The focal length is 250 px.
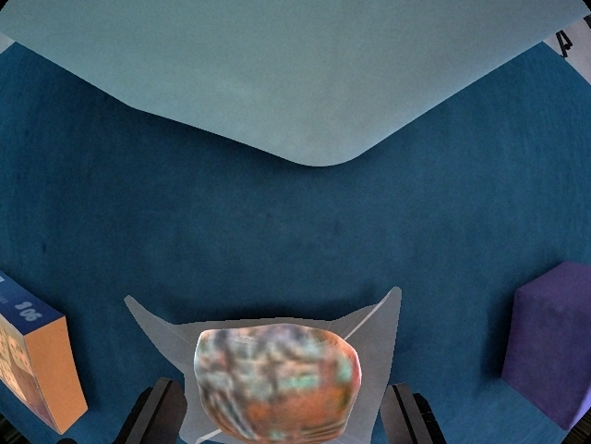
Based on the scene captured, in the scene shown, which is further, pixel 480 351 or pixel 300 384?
pixel 480 351

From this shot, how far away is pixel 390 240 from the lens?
0.103m

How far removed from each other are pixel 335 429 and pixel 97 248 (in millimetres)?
146

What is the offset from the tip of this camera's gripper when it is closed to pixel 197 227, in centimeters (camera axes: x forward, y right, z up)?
(1.4, -3.7, 6.9)

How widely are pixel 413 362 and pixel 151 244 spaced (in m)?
0.142

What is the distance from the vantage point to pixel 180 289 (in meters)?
0.103

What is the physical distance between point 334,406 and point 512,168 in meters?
0.150

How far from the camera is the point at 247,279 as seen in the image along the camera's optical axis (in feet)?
0.338

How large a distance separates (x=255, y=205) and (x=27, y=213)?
0.169 meters

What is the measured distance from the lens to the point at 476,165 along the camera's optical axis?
10.1 centimetres

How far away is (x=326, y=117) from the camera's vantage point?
38 mm

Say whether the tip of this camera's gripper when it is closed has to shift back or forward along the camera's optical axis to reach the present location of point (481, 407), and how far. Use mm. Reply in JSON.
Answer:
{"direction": "forward", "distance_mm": 21}

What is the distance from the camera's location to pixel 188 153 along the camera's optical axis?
0.101 m

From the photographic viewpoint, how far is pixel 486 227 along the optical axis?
103mm

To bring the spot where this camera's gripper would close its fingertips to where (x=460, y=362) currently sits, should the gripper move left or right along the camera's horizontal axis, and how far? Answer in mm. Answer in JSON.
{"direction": "right", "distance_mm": 100}

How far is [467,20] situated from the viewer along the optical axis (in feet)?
0.035

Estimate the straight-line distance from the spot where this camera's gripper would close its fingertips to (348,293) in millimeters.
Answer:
52

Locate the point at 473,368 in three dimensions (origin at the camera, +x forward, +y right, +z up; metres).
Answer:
(0.107, 0.108, -0.089)

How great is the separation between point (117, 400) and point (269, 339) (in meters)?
0.138

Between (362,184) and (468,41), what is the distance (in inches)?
3.52

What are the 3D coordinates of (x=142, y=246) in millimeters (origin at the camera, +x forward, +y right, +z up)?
(102, -72, -12)

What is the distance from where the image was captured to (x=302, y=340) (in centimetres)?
8.1

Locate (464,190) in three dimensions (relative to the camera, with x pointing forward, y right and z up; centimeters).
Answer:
(10.2, 8.3, 1.6)

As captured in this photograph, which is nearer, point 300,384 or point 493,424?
point 300,384

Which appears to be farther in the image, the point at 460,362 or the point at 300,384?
the point at 460,362
